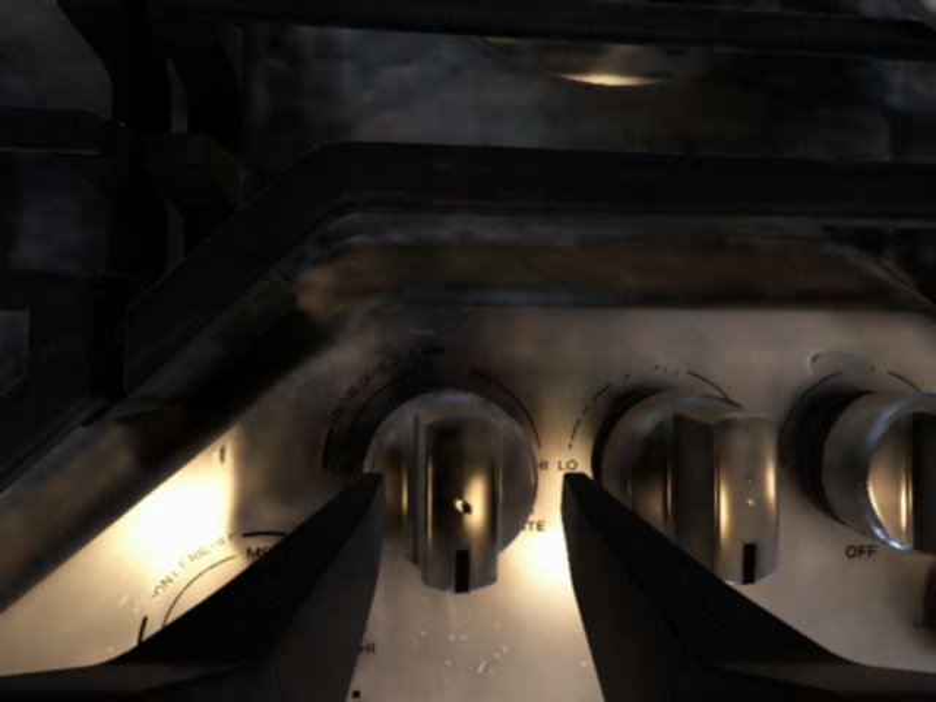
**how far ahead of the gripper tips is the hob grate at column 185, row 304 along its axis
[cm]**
Approx. 1.6 cm

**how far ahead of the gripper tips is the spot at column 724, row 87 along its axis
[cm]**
Approx. 12.6 cm

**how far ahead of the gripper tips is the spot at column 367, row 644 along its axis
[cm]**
Approx. 1.6 cm

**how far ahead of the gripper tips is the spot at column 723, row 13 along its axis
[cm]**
Approx. 5.6 cm

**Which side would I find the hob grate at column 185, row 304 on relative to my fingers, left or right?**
Left

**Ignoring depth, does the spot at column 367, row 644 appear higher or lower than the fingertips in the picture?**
Lower

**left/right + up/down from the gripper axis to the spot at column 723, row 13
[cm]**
Right 6.1 cm and up 9.8 cm

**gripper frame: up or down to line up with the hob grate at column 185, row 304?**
Up

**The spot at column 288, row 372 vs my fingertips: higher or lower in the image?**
Higher

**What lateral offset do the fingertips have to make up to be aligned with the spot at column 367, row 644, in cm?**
Left 2.9 cm

